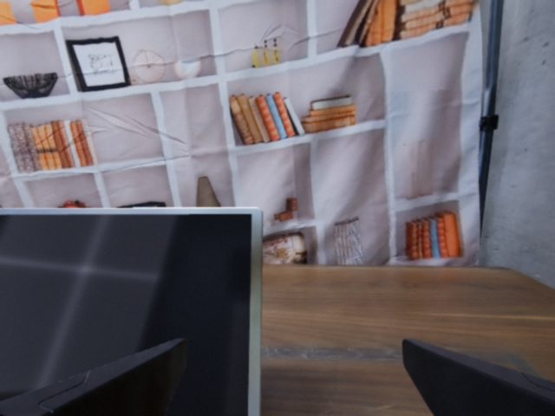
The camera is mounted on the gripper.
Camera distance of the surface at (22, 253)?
17.3 cm

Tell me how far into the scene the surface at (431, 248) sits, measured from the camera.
57.1 cm

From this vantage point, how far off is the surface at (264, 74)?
49.3 cm

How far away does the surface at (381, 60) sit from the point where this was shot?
49.0 cm

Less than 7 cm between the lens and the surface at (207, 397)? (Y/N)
N

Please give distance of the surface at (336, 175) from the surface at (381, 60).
26.4 cm

